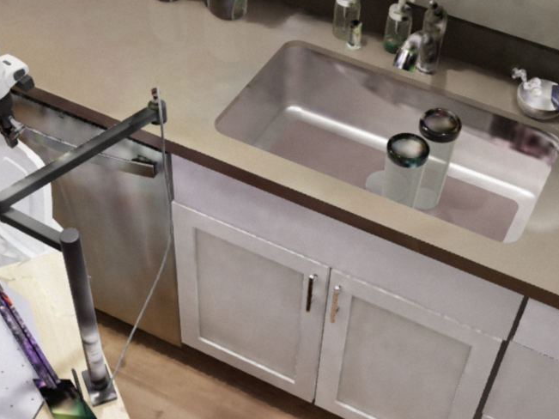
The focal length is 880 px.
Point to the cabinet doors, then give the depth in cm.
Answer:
(281, 322), 225.9 cm

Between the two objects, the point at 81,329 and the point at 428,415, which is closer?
the point at 81,329

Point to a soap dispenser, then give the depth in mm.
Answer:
(345, 5), 2181 mm

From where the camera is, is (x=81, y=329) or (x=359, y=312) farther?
(x=359, y=312)

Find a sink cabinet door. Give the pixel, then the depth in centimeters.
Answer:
(405, 348), 208.0 centimeters

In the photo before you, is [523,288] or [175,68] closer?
[523,288]

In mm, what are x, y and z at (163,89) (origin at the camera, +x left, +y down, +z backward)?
(274, -283, -2093)

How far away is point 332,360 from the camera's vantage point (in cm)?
224.4

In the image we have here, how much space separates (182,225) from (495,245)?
2.554ft

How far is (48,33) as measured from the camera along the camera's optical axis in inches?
87.79

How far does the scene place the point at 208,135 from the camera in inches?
78.30

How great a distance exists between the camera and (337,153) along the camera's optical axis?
2.29m

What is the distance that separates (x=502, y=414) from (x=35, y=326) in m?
1.08

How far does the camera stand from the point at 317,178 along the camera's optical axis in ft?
6.25

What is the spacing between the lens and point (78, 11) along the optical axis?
2.30 m

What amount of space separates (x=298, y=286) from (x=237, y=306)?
253mm

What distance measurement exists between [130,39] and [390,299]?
3.019 ft

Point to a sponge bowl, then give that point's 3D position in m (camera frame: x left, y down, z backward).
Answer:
[537, 94], at (-0.601, -0.269, -2.045)

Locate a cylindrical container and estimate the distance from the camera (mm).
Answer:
(406, 156), 1932 mm

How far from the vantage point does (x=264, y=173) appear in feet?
6.26

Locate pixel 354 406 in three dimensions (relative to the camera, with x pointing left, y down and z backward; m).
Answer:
(-0.200, 0.527, -2.355)

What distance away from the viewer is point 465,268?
5.847 ft
